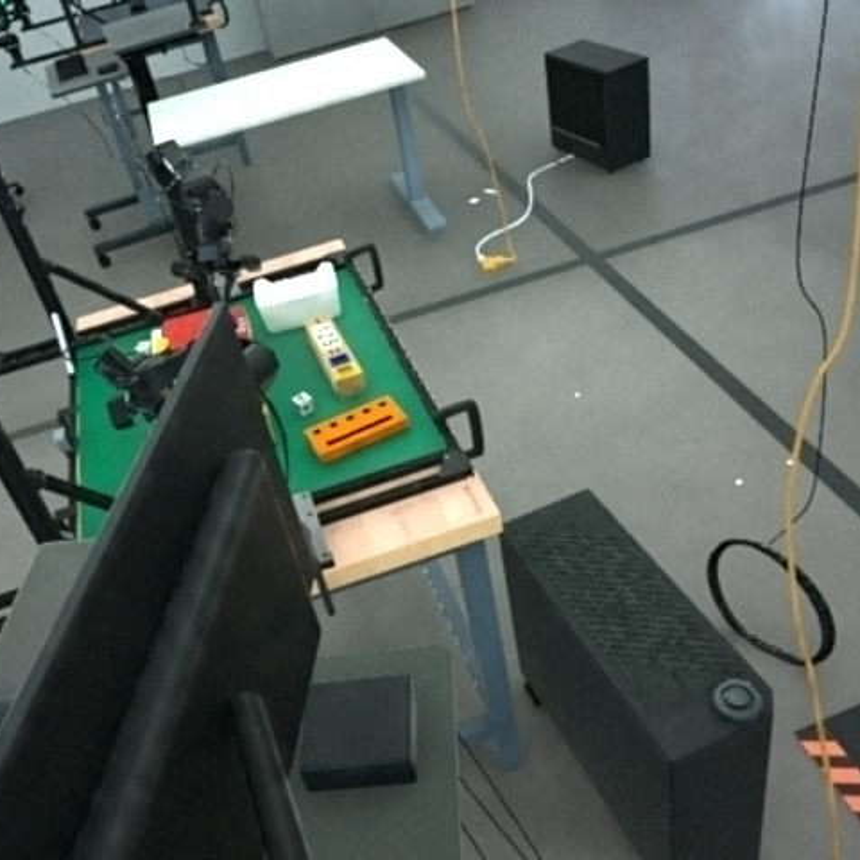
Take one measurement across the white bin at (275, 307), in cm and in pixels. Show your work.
Physical size: about 18.4 cm
Edges: (260, 308), (336, 288)
Size in the image = sqrt((336 - 260)^2 + (308 - 288)^2) = 79 px
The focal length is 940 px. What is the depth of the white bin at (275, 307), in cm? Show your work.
Depth = focal length * physical size / size in the image = 940 * 18.4 / 79 = 218.9 cm
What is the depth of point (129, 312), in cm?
248.8
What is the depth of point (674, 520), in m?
2.633
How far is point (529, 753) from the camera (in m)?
2.155
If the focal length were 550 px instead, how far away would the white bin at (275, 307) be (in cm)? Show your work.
Depth = focal length * physical size / size in the image = 550 * 18.4 / 79 = 128.1 cm
